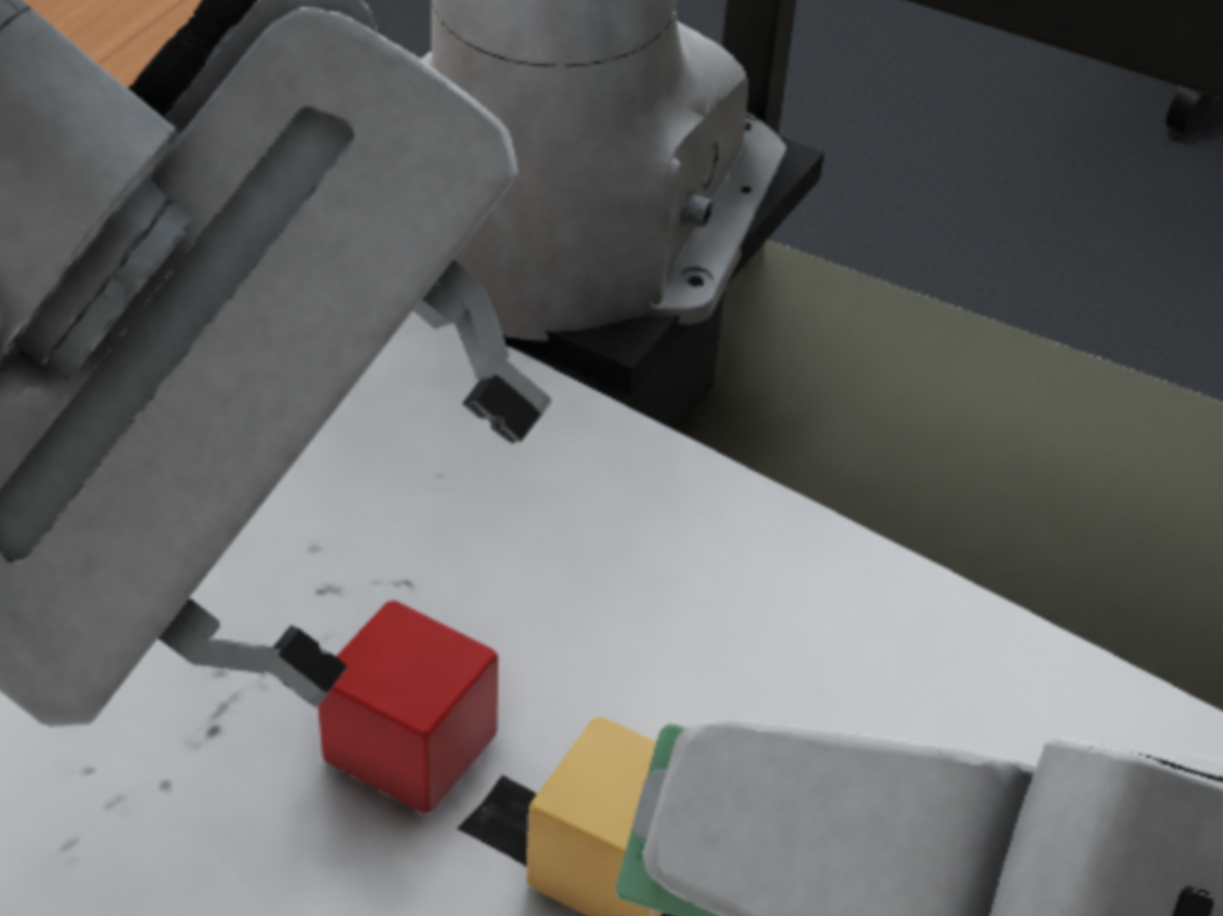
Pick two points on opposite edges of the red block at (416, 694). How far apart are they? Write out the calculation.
True size ≈ 6.5 cm
Edges: (368, 785), (452, 628)
Size in the image = √((452 − 368)² + (785 − 628)²) = 178 px
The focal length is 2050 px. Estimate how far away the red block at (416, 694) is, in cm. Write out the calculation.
Depth = focal length × true size ÷ size in the image = 2050 × 6.5 ÷ 178 = 74.9 cm
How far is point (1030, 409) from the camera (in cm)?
113.2
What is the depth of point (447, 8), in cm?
89.8
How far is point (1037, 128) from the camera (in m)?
2.306
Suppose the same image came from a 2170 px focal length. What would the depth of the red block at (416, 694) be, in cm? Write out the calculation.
Depth = focal length × true size ÷ size in the image = 2170 × 6.5 ÷ 178 = 79.2 cm
